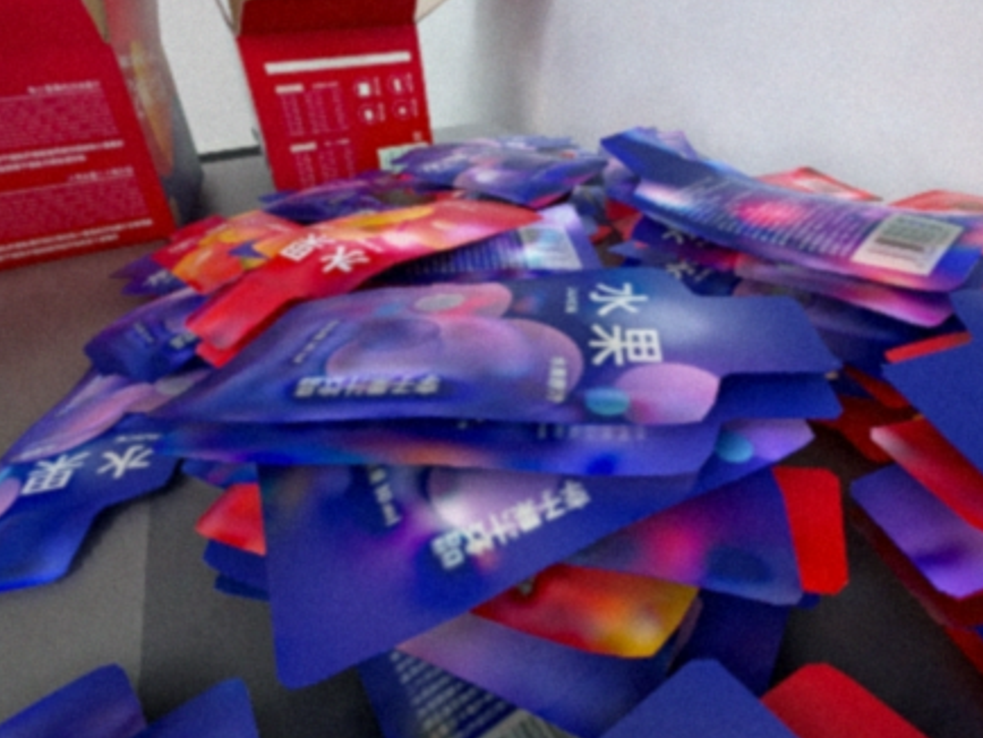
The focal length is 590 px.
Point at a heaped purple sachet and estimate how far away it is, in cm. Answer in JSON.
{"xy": [943, 241], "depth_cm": 17.6}
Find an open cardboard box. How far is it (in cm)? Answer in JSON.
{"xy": [327, 89], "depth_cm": 50.4}
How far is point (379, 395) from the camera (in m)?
0.116
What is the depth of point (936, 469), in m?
0.115
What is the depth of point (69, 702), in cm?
12.2
